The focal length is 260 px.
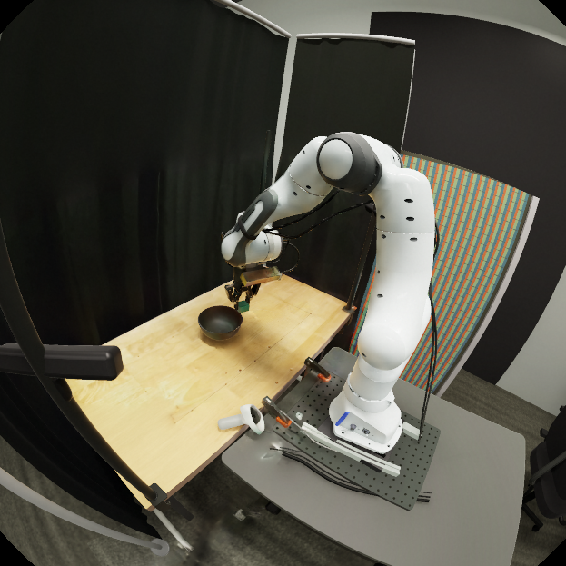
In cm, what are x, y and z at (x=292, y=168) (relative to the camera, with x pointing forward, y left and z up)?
(52.5, -2.1, 24.6)

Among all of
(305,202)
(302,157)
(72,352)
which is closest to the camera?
(72,352)

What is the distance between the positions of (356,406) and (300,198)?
50.3cm

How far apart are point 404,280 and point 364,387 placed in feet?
0.90

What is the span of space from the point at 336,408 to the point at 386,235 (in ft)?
1.53

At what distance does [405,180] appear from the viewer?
1.211 ft

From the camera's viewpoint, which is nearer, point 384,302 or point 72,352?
point 72,352

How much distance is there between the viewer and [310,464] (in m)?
0.55

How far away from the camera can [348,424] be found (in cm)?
59.2

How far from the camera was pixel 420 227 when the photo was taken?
1.248 ft

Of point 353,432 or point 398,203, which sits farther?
point 353,432

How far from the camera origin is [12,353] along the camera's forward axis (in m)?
0.16

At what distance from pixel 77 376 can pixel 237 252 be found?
50.7 cm

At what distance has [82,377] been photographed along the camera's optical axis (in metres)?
0.19

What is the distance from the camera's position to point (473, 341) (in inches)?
40.55

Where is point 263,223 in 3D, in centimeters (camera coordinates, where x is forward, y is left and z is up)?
(59.7, 4.5, 13.7)

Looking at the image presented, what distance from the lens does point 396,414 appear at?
0.58m

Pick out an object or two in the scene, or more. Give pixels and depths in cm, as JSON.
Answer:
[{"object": "dark bowl", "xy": [224, 322], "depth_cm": 101.8}, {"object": "controller", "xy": [256, 422], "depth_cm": 64.0}]
